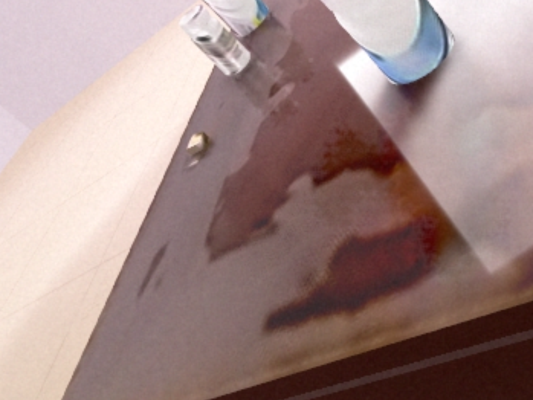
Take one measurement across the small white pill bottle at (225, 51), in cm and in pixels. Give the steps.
Physical size ≈ 5.0 cm
Endpoints: (203, 29), (242, 68)
Apparent size = √((242 - 203)² + (68 - 29)²) = 55 px
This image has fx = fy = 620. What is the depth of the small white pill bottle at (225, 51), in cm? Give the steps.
Depth = focal length × physical size / apparent size = 620 × 5.0 / 55 = 56.4 cm
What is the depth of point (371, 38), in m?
0.335
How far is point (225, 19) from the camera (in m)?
0.636
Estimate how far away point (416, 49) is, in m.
0.336
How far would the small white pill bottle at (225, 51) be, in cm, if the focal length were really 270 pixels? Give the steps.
Depth = focal length × physical size / apparent size = 270 × 5.0 / 55 = 24.5 cm
